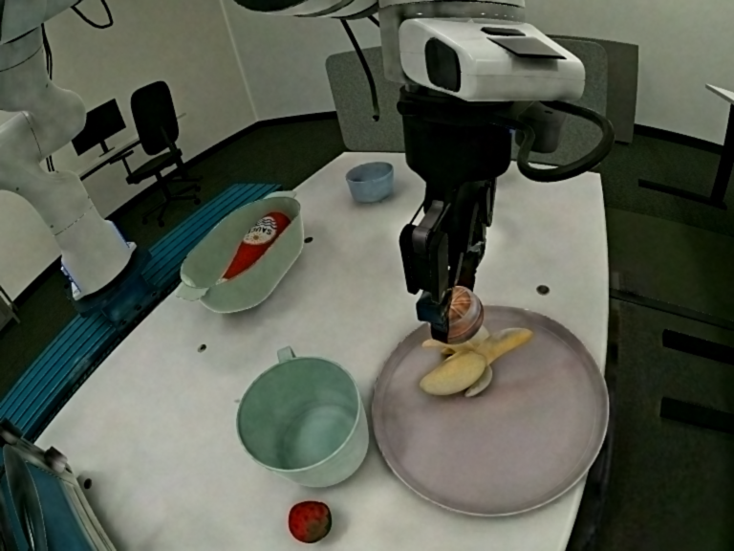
Which is further into the scene, the peeled banana located at (475, 362) or the point at (686, 275)?
The point at (686, 275).
How far is the point at (444, 40) from where the picture was taken?
12.0 cm.
Looking at this photo, is the green cup located at (330, 435) farther from the camera than the point at (81, 414)?
No.
